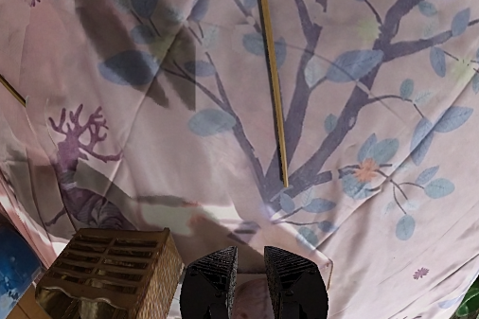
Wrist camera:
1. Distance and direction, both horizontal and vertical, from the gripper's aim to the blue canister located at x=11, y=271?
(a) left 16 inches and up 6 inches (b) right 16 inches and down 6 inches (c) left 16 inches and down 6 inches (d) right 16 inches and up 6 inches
(c)
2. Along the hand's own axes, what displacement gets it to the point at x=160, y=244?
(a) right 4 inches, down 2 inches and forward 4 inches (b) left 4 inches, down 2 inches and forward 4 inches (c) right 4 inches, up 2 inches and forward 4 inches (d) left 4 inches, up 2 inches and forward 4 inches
(b)
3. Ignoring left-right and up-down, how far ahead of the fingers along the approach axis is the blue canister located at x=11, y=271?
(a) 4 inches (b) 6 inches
(a)
